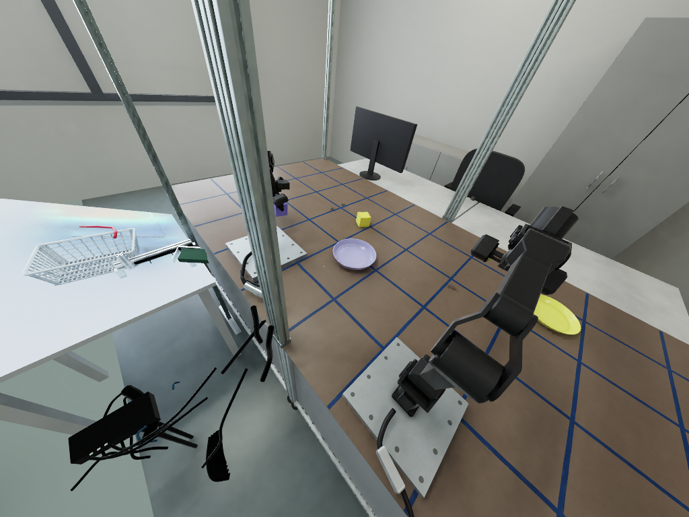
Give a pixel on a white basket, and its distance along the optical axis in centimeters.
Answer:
[79, 273], 78.7 centimeters

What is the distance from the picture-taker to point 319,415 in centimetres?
82.8

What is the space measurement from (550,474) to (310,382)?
0.61 meters

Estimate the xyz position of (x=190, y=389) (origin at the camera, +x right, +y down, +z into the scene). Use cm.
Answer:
(-88.6, 75.1, 120.4)

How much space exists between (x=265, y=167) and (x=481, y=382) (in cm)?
38.4

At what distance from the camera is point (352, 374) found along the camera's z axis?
60.3cm

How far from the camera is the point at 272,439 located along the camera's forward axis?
109.3 cm

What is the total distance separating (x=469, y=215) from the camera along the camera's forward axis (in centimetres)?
161.7

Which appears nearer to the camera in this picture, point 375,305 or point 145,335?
point 375,305

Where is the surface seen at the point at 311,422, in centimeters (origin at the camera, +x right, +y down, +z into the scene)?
(-16.4, 80.8, 103.5)

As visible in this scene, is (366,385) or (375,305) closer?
(366,385)

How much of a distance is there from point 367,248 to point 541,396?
76.3cm

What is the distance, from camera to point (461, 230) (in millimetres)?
1260

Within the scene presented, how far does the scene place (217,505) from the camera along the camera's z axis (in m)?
0.91

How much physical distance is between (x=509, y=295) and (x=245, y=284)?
0.72m

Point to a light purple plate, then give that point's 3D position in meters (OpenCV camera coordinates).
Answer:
[360, 251], at (0.078, -0.034, 0.997)

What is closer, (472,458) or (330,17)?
(472,458)

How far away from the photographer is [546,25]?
0.77 meters

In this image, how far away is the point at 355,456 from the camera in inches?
25.96
